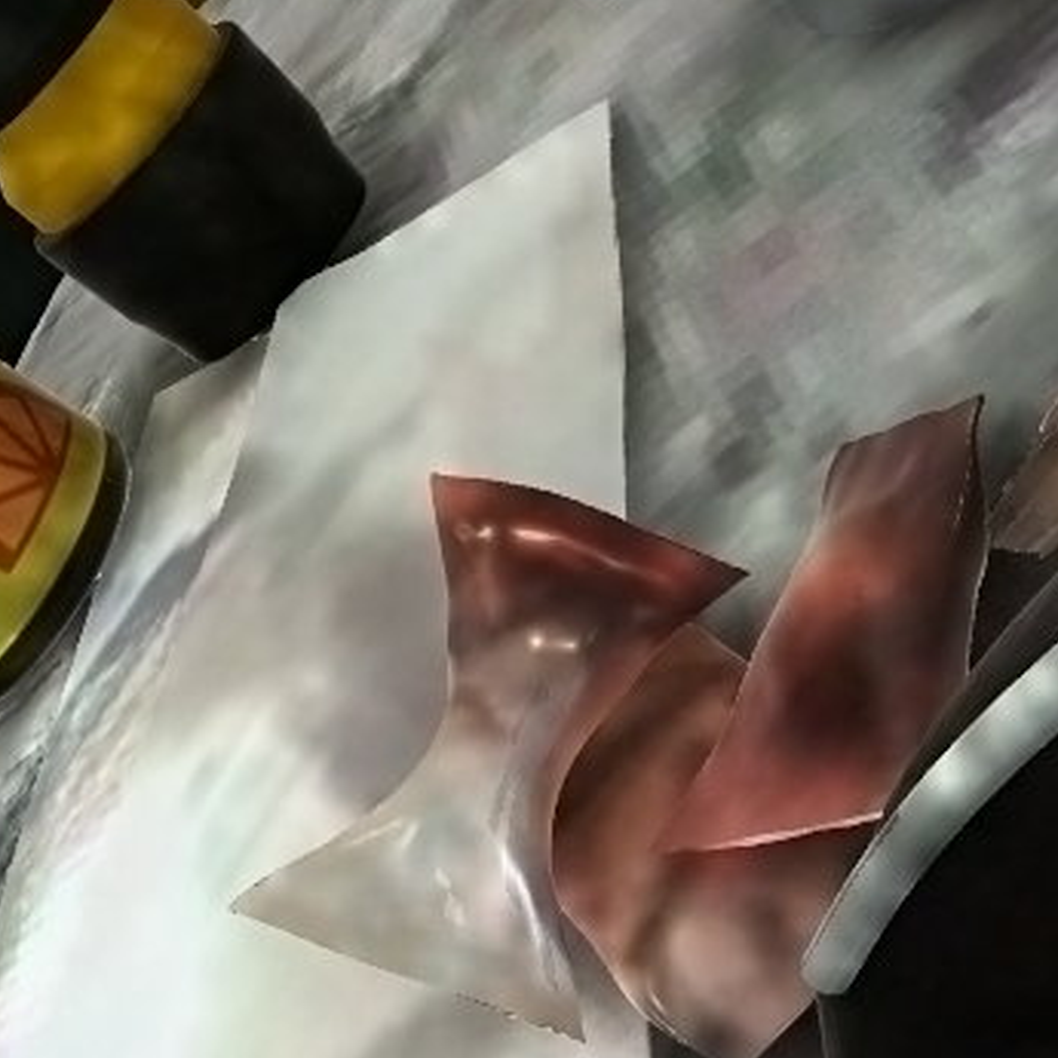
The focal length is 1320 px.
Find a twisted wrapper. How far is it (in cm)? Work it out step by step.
Location: (562, 584)
Endpoints: (404, 977), (577, 499)
Apparent size = √((577 - 404)² + (977 - 499)²) = 508 px
Physical size ≈ 5.6 cm
Distance = focal length × physical size / apparent size = 1320 × 5.6 / 508 = 14.6 cm
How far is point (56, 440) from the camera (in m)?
0.294
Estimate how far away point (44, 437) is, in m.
0.292
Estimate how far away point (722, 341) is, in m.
0.200
